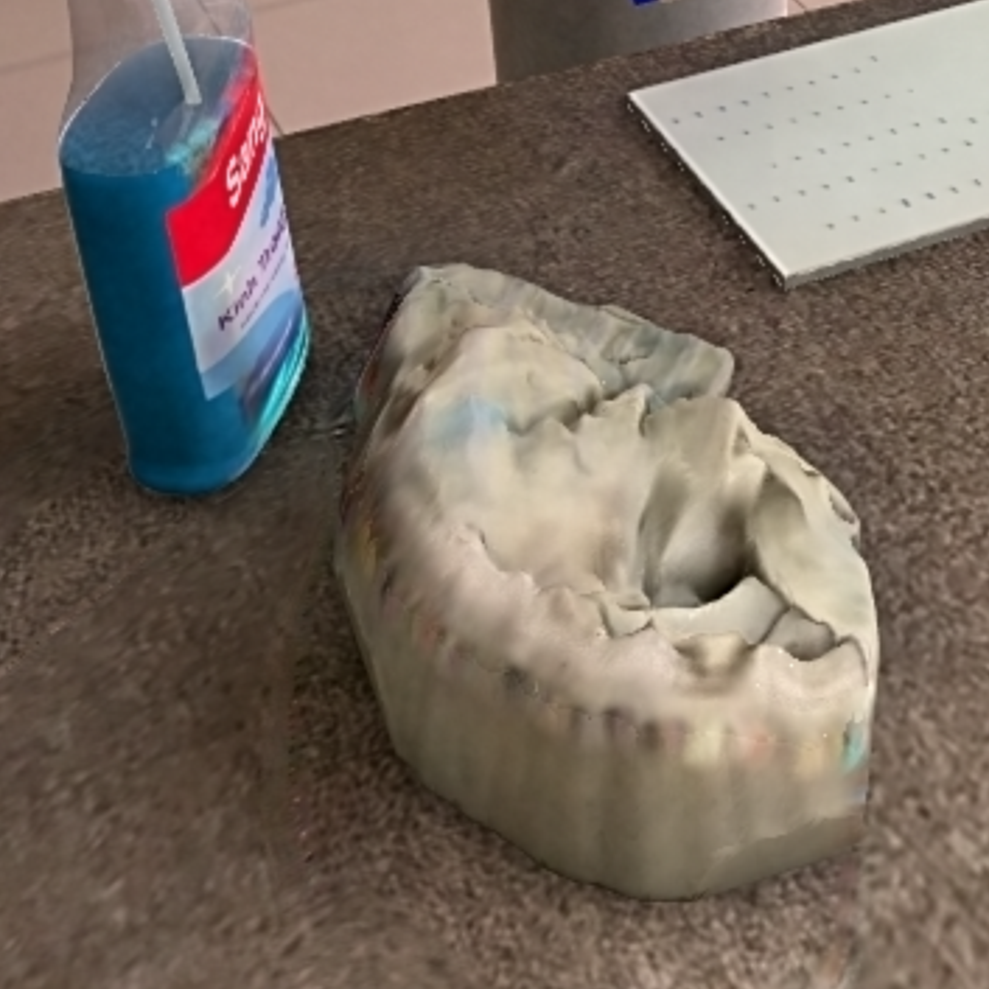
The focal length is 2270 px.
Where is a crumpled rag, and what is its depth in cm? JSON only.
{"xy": [676, 713], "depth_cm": 55.7}
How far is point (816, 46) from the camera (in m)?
0.919
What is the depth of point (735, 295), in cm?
78.5
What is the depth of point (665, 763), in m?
0.556
